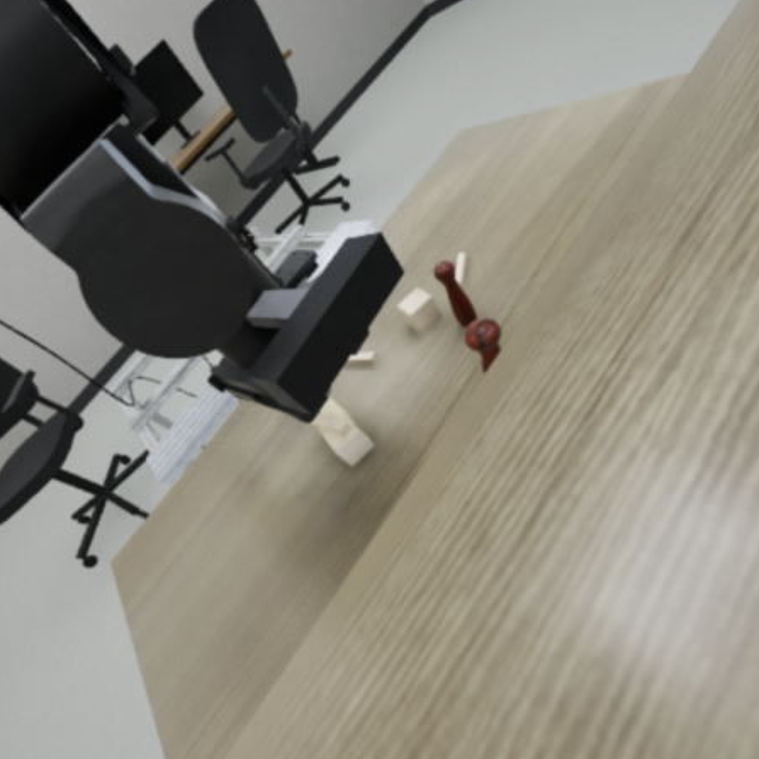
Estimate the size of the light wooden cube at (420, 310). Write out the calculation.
Physical size ≈ 3.9 cm
Opposite edges: (407, 296), (432, 324)
Apparent size = sqrt((432 - 407)^2 + (324 - 296)^2) = 38 px
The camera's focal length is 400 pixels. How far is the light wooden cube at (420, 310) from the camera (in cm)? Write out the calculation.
Depth = focal length * physical size / apparent size = 400 * 3.9 / 38 = 41.1 cm
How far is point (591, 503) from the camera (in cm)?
12.8
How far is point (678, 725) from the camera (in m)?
0.093
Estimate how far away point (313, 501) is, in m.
0.370
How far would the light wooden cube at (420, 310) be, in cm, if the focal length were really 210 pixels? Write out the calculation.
Depth = focal length * physical size / apparent size = 210 * 3.9 / 38 = 21.6 cm
